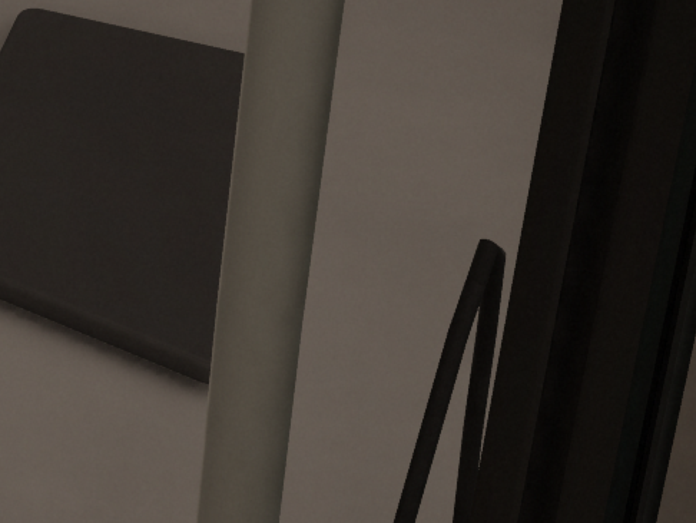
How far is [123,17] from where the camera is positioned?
1.21m

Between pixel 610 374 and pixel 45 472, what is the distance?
1.626 feet

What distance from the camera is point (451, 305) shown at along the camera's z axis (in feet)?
3.60

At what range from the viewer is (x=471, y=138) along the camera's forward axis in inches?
46.30

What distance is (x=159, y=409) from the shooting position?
1.03 meters

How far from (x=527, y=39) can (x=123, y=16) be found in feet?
0.41

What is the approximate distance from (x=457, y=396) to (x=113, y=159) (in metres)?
0.13

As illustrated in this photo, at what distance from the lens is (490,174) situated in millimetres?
1160

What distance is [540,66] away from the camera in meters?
1.22

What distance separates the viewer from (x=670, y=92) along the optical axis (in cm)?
50.0

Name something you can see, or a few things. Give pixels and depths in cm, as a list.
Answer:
- black cable [483,294]: 62.4 cm

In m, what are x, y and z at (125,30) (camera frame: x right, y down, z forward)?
(-0.067, -0.069, 1.188)

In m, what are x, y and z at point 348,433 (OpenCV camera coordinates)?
(0.000, 0.045, 1.037)

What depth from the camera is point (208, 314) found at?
1.06m

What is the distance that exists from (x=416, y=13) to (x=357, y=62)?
4.0cm
